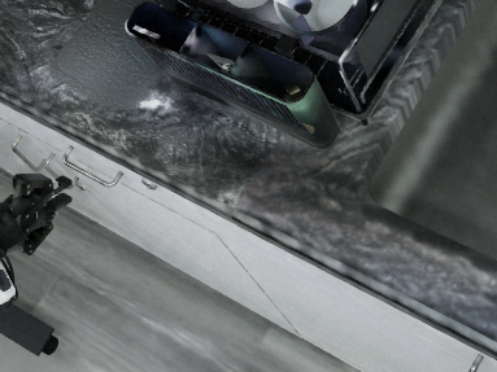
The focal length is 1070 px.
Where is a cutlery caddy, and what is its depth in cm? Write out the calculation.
Position in the image: (256, 97)
Edges: (131, 14), (329, 103)
Apparent size = sqrt((329 - 131)**2 + (103 - 14)**2) = 217 px
Physical size ~ 27.7 cm
Depth = focal length * physical size / apparent size = 1070 * 27.7 / 217 = 136.6 cm
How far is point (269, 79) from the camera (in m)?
1.342
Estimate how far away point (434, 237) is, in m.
1.255
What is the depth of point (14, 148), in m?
1.865
